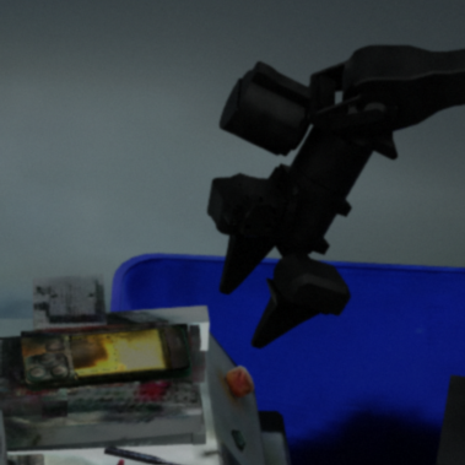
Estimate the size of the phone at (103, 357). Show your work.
Actual span ~ 15.7 cm
Edge pixels: (23, 365), (188, 350)
Span in pixels = sqrt((188 - 23)**2 + (365 - 350)**2) = 166 px
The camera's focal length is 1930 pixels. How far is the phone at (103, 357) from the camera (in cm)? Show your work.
Depth = focal length * actual span / span in pixels = 1930 * 15.7 / 166 = 182.5 cm
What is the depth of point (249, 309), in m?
2.530
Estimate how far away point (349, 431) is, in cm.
264.9
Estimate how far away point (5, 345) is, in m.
1.856
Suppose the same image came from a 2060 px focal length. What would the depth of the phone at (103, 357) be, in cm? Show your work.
Depth = focal length * actual span / span in pixels = 2060 * 15.7 / 166 = 194.8 cm
